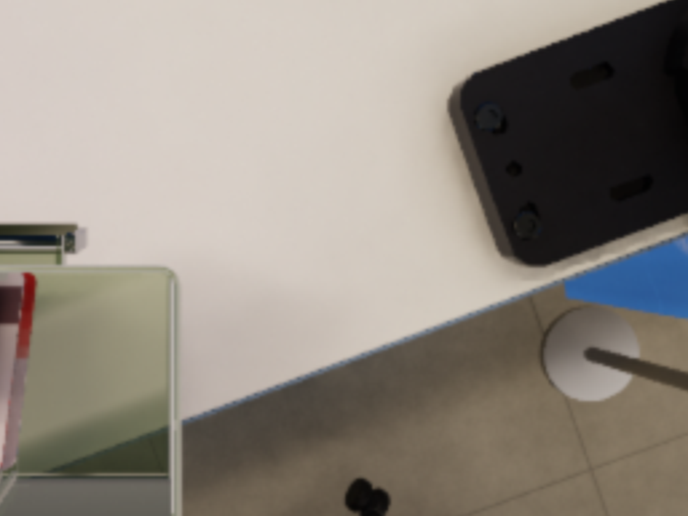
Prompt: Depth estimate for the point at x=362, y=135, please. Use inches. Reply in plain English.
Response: The point at x=362, y=135 sits about 10.1 in away.

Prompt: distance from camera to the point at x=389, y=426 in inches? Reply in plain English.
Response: Close to 41.3 in.

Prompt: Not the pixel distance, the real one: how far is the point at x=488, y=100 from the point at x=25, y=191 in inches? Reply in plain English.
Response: The distance is about 6.5 in.

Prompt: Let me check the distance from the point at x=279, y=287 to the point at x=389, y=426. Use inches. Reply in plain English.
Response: 33.0 in

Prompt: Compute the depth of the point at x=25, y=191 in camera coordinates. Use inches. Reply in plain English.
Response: I'd estimate 8.9 in.

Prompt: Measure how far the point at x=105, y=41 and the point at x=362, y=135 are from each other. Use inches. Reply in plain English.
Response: It's about 3.9 in.

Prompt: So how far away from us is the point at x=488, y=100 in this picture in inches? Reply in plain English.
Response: 9.7 in, roughly.

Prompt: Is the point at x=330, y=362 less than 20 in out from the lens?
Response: yes

